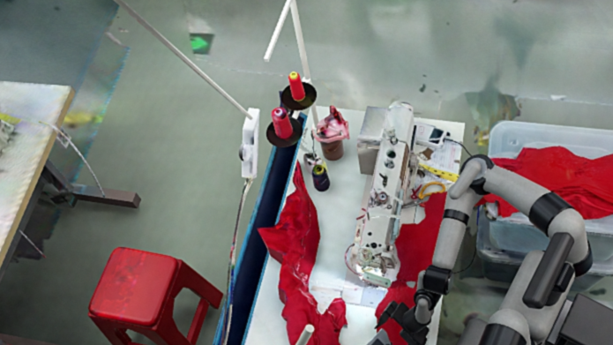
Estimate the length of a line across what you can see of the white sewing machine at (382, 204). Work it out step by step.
Physical size ≈ 62.2 cm
Endpoints: (372, 307), (393, 105)
Size in the image = sqrt((393 - 372)^2 + (307 - 105)^2) = 203 px
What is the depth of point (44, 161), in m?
2.397
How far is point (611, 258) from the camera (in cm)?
246.8
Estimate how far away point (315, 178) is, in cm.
213.7
